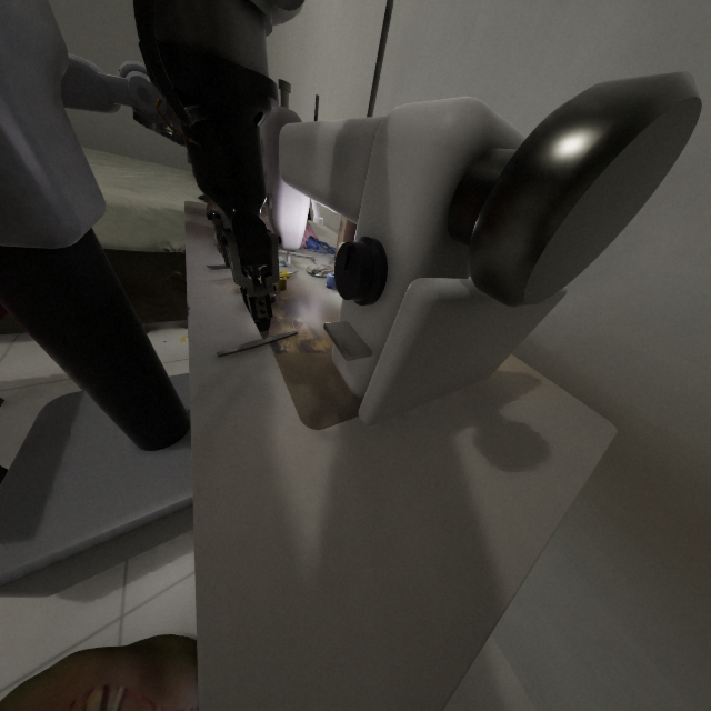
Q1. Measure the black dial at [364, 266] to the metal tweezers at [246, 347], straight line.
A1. Approx. 7.2in.

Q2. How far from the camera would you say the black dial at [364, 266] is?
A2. Approx. 5.7in.

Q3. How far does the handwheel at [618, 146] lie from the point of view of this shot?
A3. Approx. 2.4in.

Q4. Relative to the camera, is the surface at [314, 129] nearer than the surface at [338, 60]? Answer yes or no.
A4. Yes.

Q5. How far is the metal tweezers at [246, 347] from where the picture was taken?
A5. Approx. 10.0in.

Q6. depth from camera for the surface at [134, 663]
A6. Approx. 16.5in.

